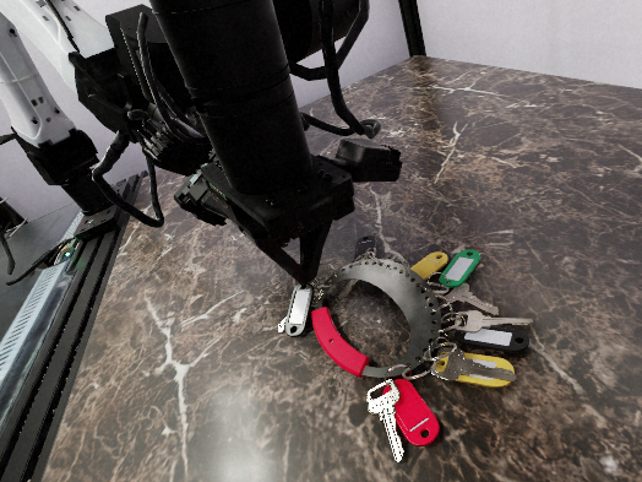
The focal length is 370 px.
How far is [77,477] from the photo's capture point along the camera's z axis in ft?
0.928

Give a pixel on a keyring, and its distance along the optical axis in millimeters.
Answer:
(417,323), 254 millimeters

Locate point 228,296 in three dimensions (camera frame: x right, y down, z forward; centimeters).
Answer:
(-8.9, 6.5, 40.4)

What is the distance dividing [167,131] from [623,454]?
0.342 metres

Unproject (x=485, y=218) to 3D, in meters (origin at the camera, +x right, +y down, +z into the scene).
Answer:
(0.162, -0.017, 0.340)

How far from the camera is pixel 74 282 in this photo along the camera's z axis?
0.586 meters

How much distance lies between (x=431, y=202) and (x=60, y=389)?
1.386ft

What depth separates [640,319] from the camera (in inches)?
7.84

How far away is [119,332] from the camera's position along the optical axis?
428mm

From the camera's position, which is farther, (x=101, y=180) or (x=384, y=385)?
(x=101, y=180)

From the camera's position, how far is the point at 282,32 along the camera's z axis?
9.54 inches

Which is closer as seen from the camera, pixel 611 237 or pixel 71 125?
pixel 611 237

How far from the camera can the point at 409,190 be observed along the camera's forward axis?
43.7 cm

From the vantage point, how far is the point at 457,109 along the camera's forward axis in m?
0.580

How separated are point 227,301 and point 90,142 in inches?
19.40

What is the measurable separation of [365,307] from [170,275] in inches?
11.27

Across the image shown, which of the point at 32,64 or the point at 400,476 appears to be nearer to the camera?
the point at 400,476

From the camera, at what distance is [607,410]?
16.7 centimetres
